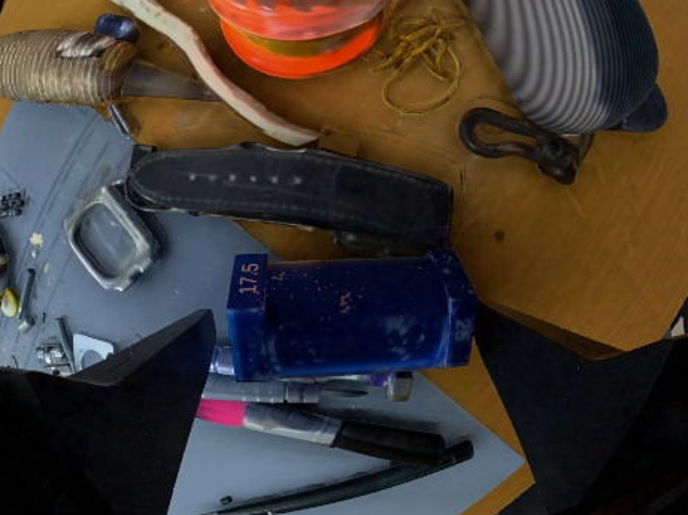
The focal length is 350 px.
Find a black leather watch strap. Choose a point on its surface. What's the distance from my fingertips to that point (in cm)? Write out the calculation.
Where the fingertips would meet: at (346, 320), depth ≈ 11.2 cm
Black leather watch strap: at (349, 199), depth ≈ 10.6 cm
Ahead = object depth - fingertip depth = 10.6 - 11.2 = -0.6 cm
Right of the fingertips ≈ 0.1 cm
Down from the fingertips ≈ -3.8 cm
Total distance = √(ahead² + right² + down²) = √((-0.6)² + 0.1² + (-3.8)²) = 3.8 cm
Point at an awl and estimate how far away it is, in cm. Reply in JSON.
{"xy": [45, 55], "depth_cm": 7.7}
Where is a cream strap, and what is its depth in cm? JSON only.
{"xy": [251, 111], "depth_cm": 9.7}
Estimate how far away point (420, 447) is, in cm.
13.4
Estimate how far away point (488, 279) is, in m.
0.130
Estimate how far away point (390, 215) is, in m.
0.108
